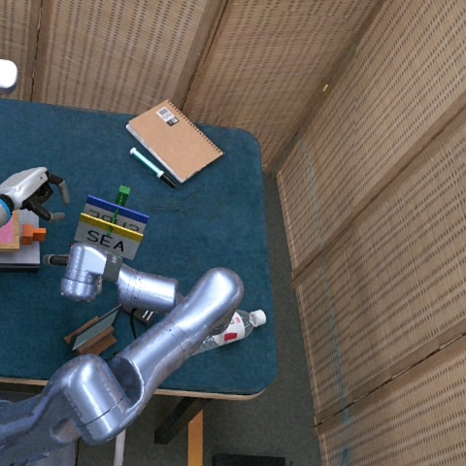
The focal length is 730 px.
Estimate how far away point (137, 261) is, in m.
1.657
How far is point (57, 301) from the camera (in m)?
1.574
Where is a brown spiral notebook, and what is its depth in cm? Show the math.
Pixel: (189, 146)
Endpoints: (146, 111), (202, 167)
Apparent size = √((202 - 146)² + (167 - 111)²) = 79 px
Physical size ≈ 20.8 cm
Distance = focal length × physical size / apparent size = 730 × 20.8 / 79 = 192.2 cm
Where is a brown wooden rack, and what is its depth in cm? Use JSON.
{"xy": [93, 346], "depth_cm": 152.4}
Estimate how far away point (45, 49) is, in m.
2.318
